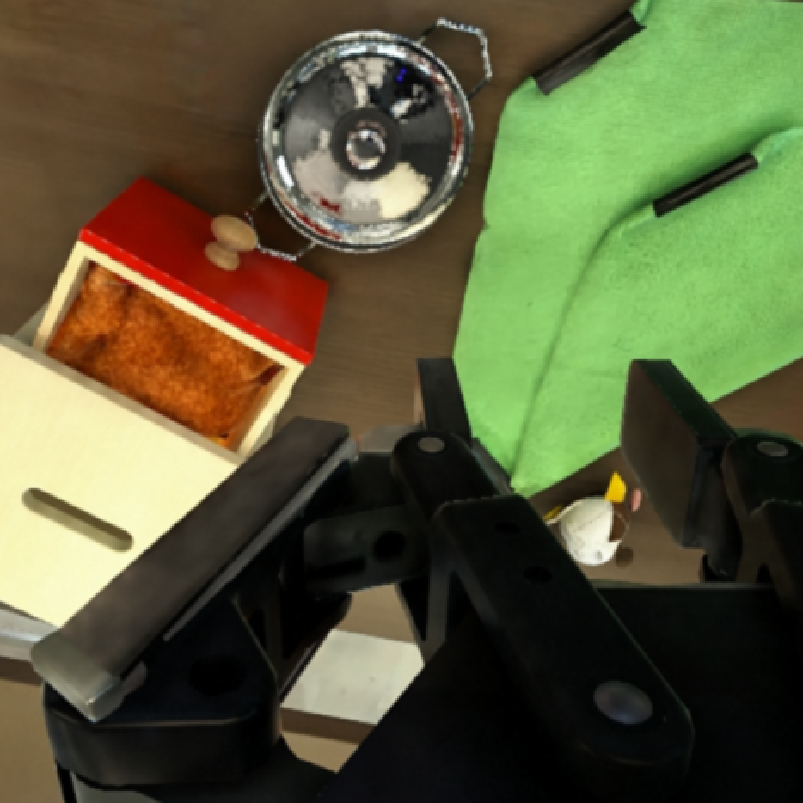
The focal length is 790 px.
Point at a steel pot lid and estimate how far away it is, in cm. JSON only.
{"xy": [361, 165], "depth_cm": 36.5}
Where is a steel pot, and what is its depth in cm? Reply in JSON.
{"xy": [336, 243], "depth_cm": 39.9}
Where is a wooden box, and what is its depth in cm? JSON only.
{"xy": [47, 509], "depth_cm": 40.2}
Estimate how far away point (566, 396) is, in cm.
45.5
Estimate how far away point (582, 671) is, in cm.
7.3
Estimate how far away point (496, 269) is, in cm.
42.5
